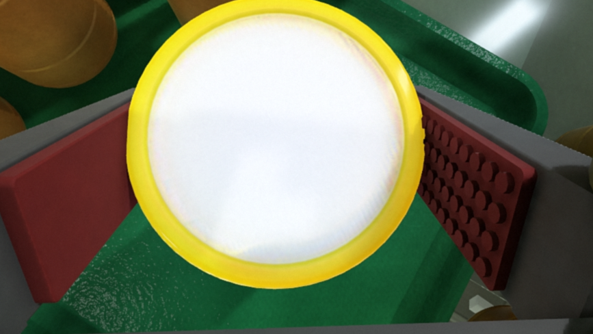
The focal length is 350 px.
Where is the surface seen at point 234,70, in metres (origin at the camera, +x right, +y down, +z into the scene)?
(-0.014, -0.022, 0.080)

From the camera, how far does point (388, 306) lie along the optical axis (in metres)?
0.221

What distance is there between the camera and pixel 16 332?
0.050 m

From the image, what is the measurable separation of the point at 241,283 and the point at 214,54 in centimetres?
5.2

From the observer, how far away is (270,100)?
7.9cm

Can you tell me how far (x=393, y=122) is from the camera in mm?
80

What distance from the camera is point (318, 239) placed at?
0.248 ft

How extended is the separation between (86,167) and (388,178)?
60 mm

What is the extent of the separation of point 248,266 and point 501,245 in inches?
1.87

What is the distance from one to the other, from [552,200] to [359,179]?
0.038 m

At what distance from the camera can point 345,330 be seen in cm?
2.2

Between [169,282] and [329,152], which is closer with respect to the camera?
[329,152]

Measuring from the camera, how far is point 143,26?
0.788ft

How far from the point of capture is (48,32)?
18.1cm

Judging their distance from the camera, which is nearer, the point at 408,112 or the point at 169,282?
the point at 408,112

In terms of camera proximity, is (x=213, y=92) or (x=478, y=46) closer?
(x=213, y=92)

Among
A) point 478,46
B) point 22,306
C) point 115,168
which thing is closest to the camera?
point 22,306

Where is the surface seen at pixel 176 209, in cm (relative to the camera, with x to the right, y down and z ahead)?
(-2.6, 0.9, 7.6)

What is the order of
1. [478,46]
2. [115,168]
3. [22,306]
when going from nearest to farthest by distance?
[22,306]
[115,168]
[478,46]

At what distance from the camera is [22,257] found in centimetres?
5.0

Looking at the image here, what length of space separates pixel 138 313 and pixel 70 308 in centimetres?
4.2

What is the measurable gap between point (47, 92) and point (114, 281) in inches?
5.28

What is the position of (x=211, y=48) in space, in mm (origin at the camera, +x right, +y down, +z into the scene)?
(-20, -28, 81)
